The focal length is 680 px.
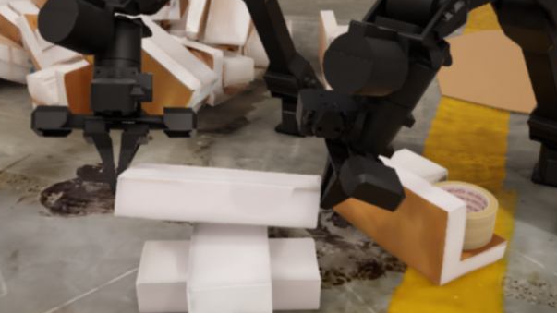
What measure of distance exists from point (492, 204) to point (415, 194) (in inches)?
4.77

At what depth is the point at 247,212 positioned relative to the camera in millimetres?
759

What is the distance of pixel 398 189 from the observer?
2.182 ft

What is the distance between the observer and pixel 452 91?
1.450 meters

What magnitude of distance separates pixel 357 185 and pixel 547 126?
0.492 m

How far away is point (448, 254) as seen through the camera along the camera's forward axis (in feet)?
2.771

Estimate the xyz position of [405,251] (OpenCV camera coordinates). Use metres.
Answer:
(0.169, 0.126, 0.899)

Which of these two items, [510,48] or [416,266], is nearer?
[416,266]

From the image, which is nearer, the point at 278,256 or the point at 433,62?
the point at 433,62

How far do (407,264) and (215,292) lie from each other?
0.304 m

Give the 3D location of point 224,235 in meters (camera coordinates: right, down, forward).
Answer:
(-0.064, 0.094, 0.799)

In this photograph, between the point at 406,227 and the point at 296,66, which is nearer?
the point at 406,227

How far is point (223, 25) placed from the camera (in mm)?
1401

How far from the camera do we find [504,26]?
2.870 feet

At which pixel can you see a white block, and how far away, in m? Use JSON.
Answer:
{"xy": [292, 190], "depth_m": 0.756}

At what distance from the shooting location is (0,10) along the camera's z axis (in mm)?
1626

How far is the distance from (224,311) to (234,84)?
76.5 cm

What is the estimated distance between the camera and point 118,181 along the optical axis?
754mm
